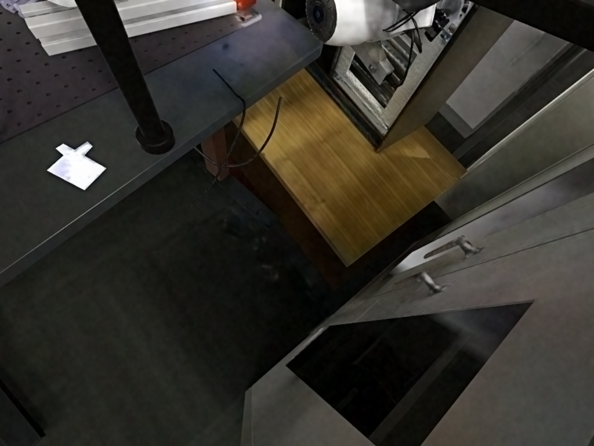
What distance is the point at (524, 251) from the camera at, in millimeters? 373
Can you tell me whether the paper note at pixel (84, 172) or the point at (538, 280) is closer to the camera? point at (538, 280)
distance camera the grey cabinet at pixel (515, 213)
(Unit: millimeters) 566
